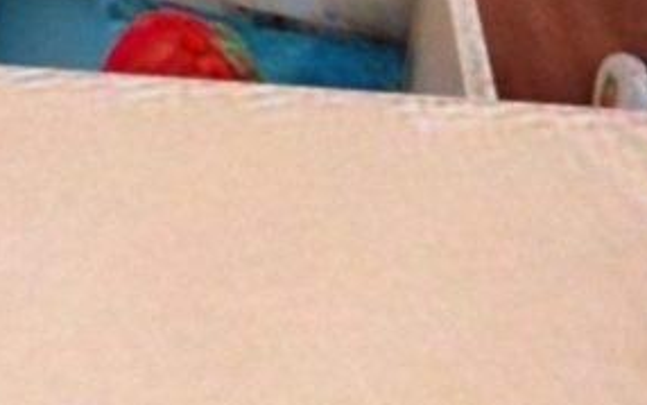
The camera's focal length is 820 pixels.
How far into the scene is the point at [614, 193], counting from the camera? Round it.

About 10 cm from the camera.

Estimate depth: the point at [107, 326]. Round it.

The camera is 8 cm from the point at [107, 326].

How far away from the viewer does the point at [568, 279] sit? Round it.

The camera is 9 cm from the point at [568, 279].

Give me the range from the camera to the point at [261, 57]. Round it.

21 cm from the camera.

